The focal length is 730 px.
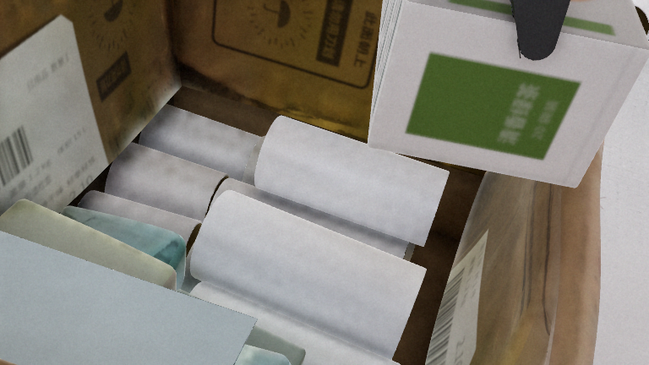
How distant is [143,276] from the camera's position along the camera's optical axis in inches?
11.75

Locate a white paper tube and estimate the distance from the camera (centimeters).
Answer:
(324,168), 39.2 centimeters

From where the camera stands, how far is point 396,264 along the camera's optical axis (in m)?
0.333

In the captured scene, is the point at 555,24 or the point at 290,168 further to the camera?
the point at 290,168

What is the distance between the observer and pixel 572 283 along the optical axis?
0.208 m

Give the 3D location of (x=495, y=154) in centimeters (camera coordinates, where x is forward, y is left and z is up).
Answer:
(18.9, -4.4, 0.7)

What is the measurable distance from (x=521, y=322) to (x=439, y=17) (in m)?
0.113

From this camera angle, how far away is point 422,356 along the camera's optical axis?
16.08 inches

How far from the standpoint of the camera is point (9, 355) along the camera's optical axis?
22.7cm

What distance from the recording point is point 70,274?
25.3cm

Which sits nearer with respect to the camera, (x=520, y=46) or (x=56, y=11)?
(x=520, y=46)

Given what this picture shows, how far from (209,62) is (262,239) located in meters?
0.148

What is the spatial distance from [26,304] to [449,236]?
0.298m

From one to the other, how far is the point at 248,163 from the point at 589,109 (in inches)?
11.25

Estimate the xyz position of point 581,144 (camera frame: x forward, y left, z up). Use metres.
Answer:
(0.184, -0.065, 0.010)

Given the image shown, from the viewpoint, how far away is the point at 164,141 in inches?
17.75

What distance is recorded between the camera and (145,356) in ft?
0.757

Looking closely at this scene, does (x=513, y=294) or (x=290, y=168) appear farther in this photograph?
(x=290, y=168)
